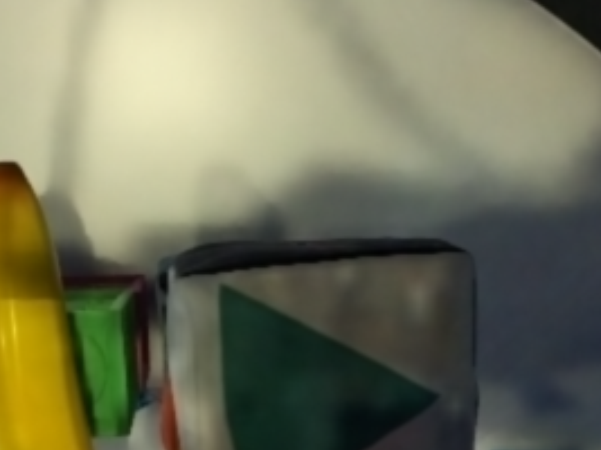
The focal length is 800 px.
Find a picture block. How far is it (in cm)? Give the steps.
Location: (368, 372)
Opposite edges: (173, 399), (479, 393)
Size in pixels = √((479 − 173)² + (399 − 393)²) = 306 px
Real size ≈ 8.0 cm
Distance from the camera = focal length × real size ÷ size in pixels = 800 × 8.0 ÷ 306 = 20.9 cm
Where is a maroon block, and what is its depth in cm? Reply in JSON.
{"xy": [142, 307], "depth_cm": 42.6}
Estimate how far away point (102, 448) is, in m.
0.45
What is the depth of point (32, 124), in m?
0.41
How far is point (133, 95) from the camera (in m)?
0.41
